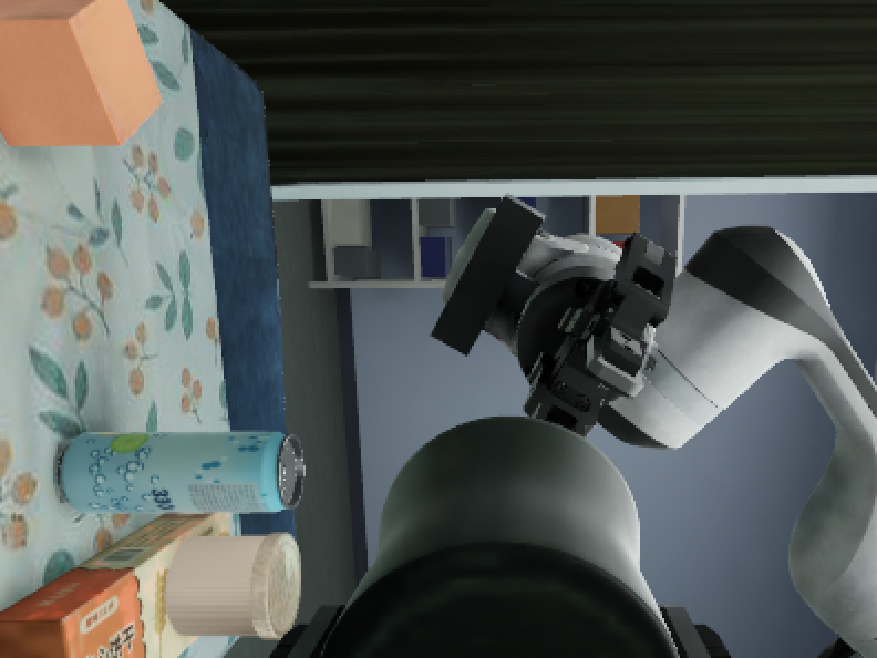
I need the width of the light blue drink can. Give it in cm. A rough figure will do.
5
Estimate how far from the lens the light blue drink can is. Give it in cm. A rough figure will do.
46
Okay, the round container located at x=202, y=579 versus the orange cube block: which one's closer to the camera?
orange cube block
